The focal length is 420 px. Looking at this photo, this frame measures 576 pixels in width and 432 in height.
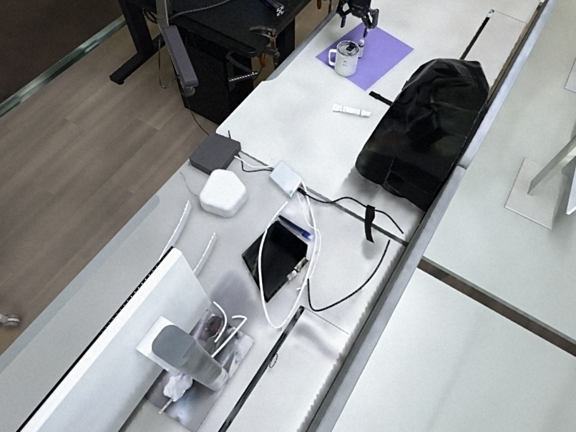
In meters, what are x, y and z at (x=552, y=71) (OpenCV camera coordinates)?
(1.092, -0.595, 1.642)

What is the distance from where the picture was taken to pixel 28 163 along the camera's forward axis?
7.523ft

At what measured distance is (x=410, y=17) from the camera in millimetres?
1788

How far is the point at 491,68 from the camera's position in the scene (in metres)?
1.647

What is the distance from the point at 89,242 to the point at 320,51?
1.409 m

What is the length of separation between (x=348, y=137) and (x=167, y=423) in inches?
40.72

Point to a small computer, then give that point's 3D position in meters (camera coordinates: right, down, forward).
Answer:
(207, 159), at (-0.264, -0.186, 1.384)

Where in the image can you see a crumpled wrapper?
[175, 393]

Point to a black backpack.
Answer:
(448, 112)

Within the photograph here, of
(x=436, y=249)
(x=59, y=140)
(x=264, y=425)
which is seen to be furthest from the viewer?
(x=59, y=140)

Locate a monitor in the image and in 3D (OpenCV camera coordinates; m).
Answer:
(150,319), at (-0.248, 0.187, 0.781)

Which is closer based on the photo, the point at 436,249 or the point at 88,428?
the point at 88,428

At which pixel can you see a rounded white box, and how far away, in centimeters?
(227, 195), 129.0 centimeters

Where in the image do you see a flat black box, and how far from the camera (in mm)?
(280, 269), 1235 mm

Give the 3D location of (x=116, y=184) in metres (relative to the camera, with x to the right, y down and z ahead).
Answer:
(-0.893, -0.168, 2.234)

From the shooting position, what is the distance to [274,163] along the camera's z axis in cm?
143.0

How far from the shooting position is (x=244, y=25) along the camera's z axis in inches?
63.28

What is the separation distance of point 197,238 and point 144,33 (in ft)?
5.716

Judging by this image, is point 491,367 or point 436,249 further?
point 436,249

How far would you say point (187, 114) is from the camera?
8.043 ft

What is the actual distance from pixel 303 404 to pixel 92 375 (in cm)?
57.3

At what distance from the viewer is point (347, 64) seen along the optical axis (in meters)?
1.557

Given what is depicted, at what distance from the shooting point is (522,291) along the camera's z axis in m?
1.219
